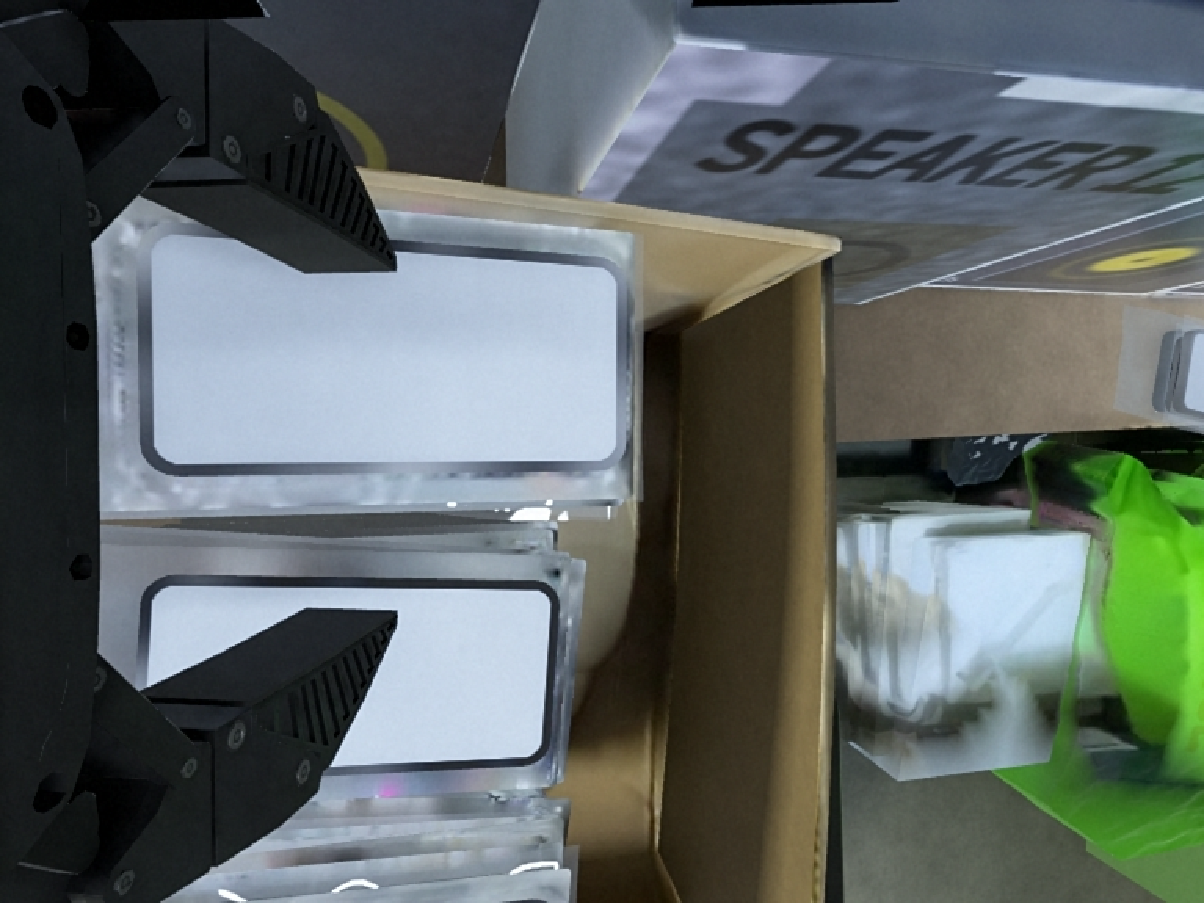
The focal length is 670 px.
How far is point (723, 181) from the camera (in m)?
0.265
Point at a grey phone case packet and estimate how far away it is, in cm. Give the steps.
Location: (1142, 370)
Opposite edges: (1158, 421), (1169, 313)
Span in the image = √((1169 - 1158)² + (421 - 313)²) = 109 px
True span ≈ 10.3 cm
Distance from the camera = focal length × true span / span in the image = 670 × 10.3 / 109 = 63.3 cm
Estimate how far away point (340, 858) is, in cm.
26.2
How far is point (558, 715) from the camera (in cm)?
28.4
